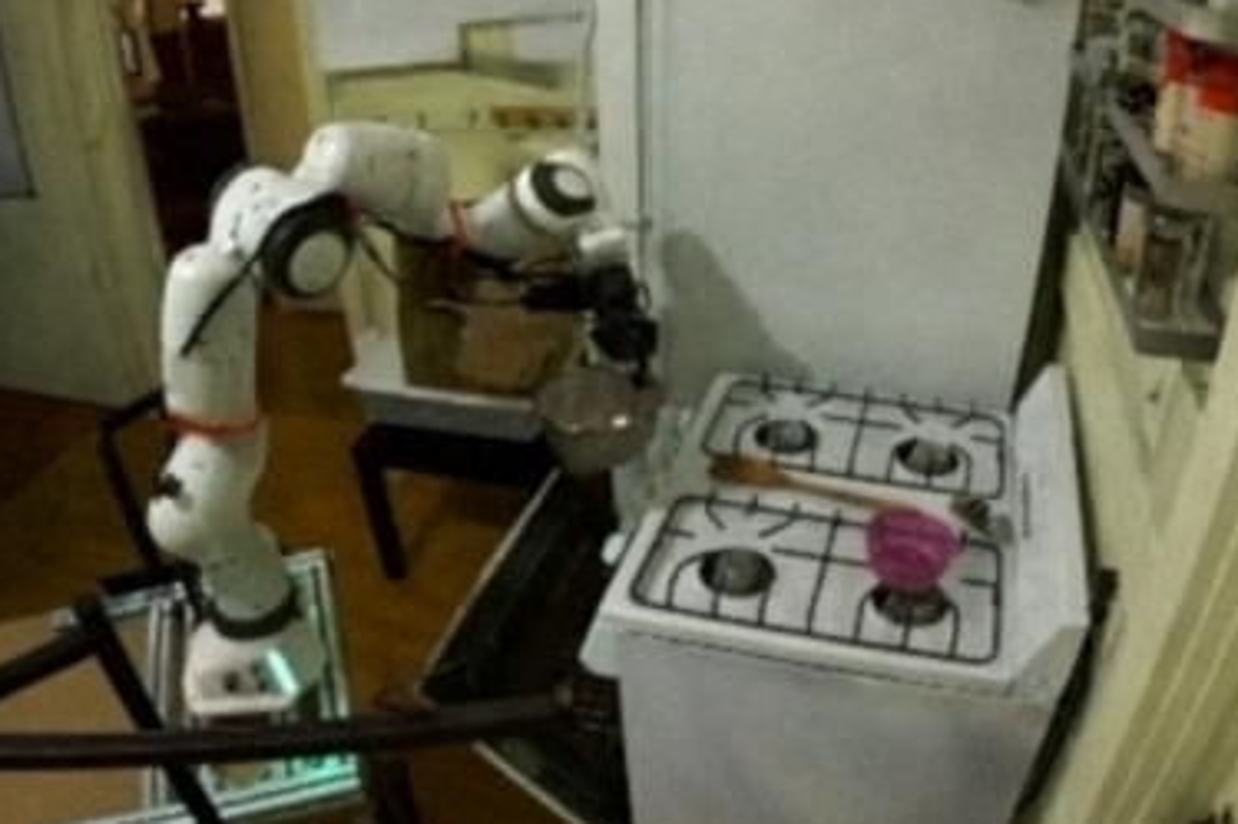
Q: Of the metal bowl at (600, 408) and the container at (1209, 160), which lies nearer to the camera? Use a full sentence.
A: Of the metal bowl at (600, 408) and the container at (1209, 160), the camera is closer to the container.
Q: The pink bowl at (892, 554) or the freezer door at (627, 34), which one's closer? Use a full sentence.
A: Depth-wise, of the freezer door at (627, 34) and the pink bowl at (892, 554), the nearer is the pink bowl.
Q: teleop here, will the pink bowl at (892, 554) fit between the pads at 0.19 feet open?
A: No.
